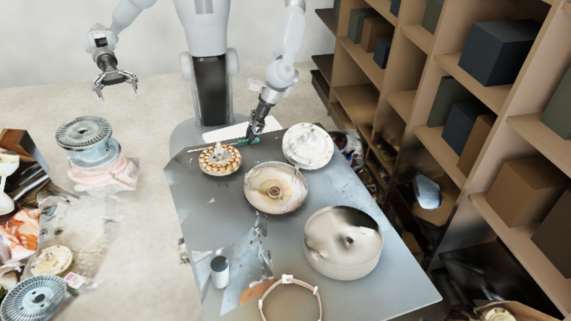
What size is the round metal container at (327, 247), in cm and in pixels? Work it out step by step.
True span ≈ 21.7 cm
Opposite edges: (304, 231), (380, 253)
Apparent span = √((380 - 304)² + (253 - 231)²) = 79 px
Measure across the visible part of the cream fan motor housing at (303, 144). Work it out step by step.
True span ≈ 18.8 cm
Opposite edges: (283, 136), (331, 156)
Apparent span = √((331 - 283)² + (156 - 136)²) = 52 px
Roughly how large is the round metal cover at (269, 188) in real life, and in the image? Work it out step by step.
True span ≈ 20.9 cm
Opposite edges: (243, 188), (307, 188)
Apparent span = 307 - 243 = 64 px
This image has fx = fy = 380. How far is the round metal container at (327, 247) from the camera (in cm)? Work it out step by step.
Depth = focal length × true span / apparent span = 380 × 21.7 / 79 = 104.4 cm
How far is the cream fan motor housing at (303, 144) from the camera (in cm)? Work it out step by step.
Depth = focal length × true span / apparent span = 380 × 18.8 / 52 = 137.4 cm
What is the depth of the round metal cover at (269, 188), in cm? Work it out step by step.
Depth = focal length × true span / apparent span = 380 × 20.9 / 64 = 124.1 cm
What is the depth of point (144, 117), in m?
2.814
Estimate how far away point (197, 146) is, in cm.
142.3
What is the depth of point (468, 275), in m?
1.580
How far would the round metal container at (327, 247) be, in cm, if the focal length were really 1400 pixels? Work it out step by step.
Depth = focal length × true span / apparent span = 1400 × 21.7 / 79 = 384.6 cm
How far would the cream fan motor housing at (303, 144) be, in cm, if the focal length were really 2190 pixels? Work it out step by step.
Depth = focal length × true span / apparent span = 2190 × 18.8 / 52 = 791.8 cm
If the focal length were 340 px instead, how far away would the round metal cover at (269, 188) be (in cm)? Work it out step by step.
Depth = focal length × true span / apparent span = 340 × 20.9 / 64 = 111.0 cm
